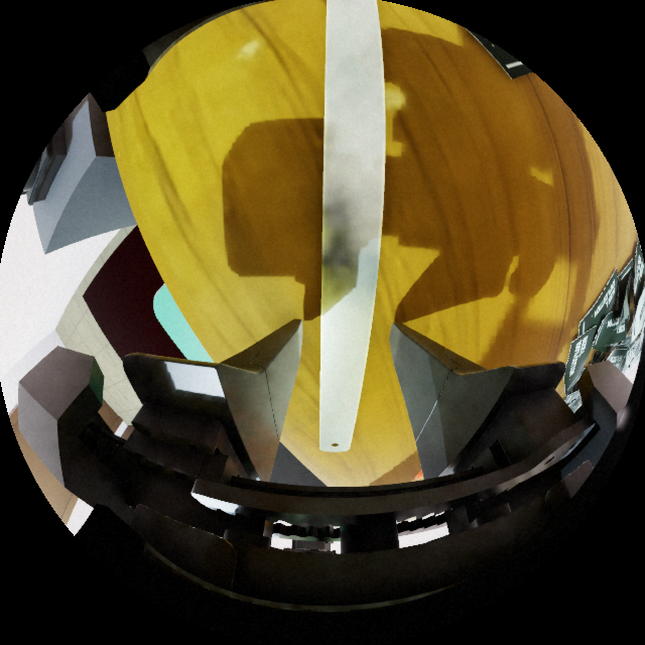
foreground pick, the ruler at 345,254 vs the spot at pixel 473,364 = The spot at pixel 473,364
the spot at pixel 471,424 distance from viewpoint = 47 mm
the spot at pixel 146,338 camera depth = 1035 mm
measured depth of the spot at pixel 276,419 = 72 mm
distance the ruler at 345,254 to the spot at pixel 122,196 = 238 mm
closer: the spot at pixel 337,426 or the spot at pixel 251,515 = The spot at pixel 251,515
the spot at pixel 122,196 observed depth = 138 mm
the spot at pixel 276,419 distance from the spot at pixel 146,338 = 1395 mm
